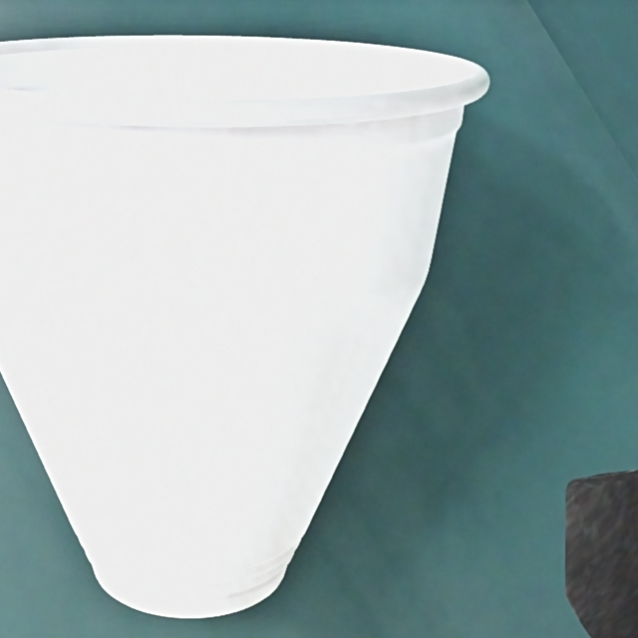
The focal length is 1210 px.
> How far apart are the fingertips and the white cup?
Approx. 3.6 cm.
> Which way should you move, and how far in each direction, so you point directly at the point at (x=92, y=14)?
Left: 1.7 cm, up: 5.3 cm.
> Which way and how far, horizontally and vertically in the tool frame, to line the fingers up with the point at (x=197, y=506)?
Right: 0.1 cm, down: 1.6 cm.
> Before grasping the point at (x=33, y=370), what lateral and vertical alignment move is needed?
Left: 2.0 cm, up: 0.4 cm.
